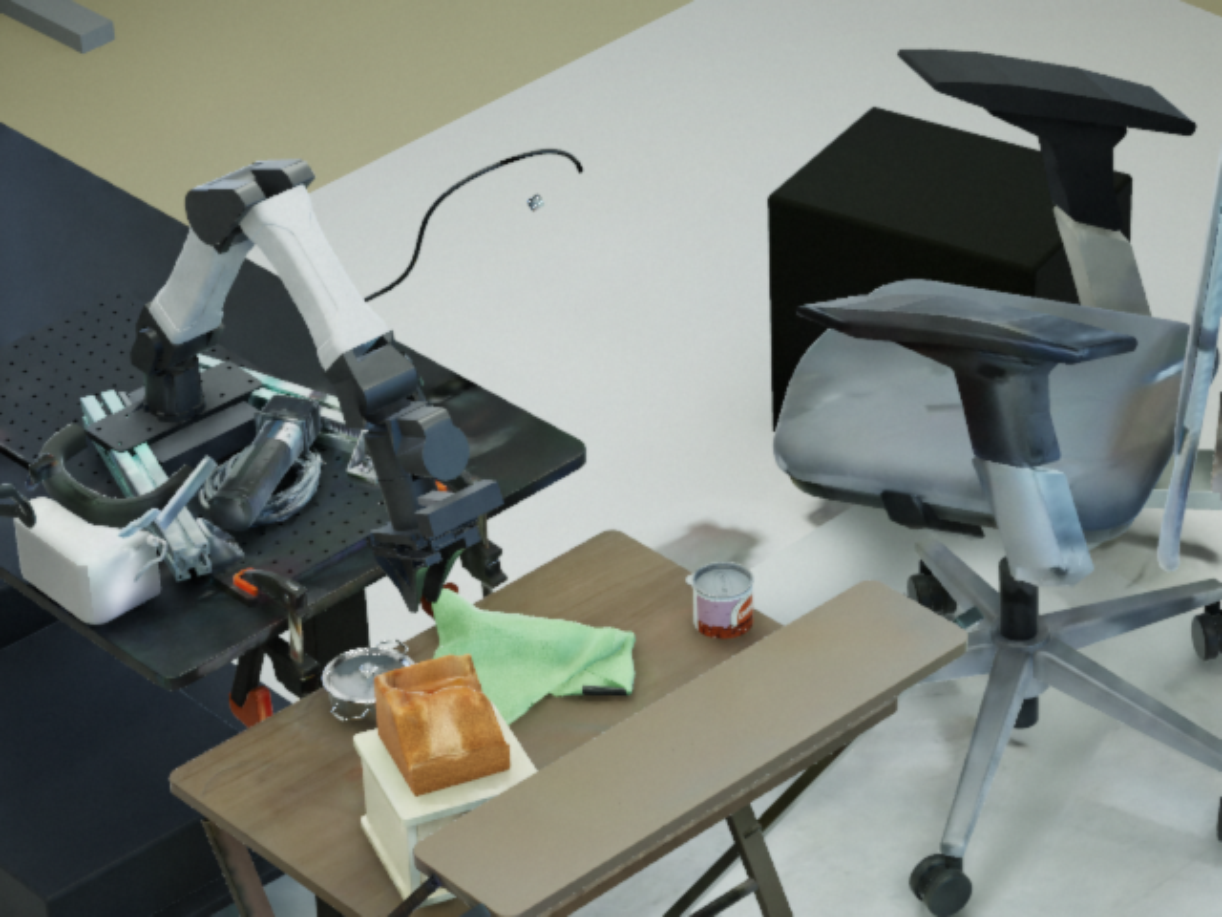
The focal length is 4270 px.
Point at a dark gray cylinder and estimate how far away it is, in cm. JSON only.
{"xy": [272, 446], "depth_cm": 462.4}
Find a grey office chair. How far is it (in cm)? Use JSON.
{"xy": [984, 451], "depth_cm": 491.8}
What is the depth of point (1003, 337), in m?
4.808
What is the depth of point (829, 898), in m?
5.265
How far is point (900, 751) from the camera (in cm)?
550.5
